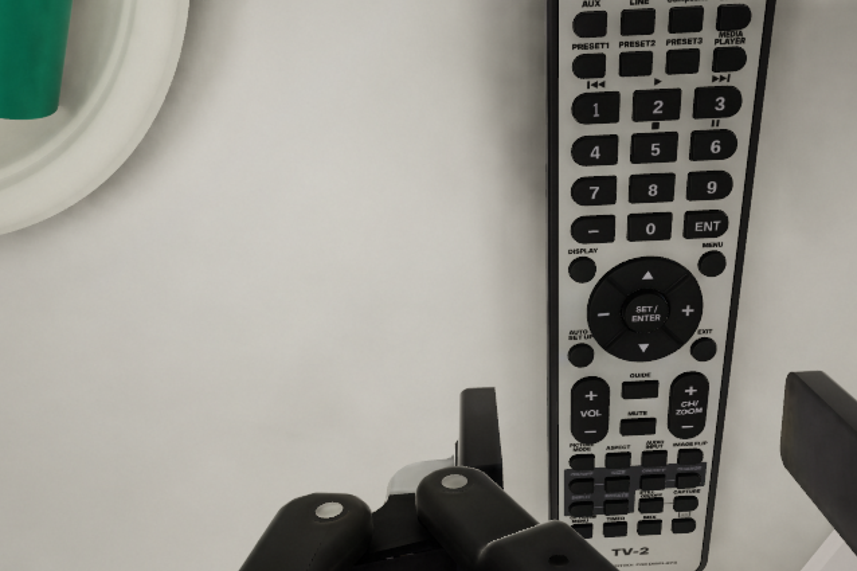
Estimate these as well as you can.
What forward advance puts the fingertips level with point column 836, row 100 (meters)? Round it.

0.05 meters

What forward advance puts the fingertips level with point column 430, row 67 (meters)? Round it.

0.05 meters

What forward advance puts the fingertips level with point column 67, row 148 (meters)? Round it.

0.04 meters

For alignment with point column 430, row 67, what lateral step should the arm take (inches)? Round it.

left by 2 inches

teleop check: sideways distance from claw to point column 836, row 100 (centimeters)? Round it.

right by 6 centimeters

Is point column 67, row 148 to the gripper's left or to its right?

left

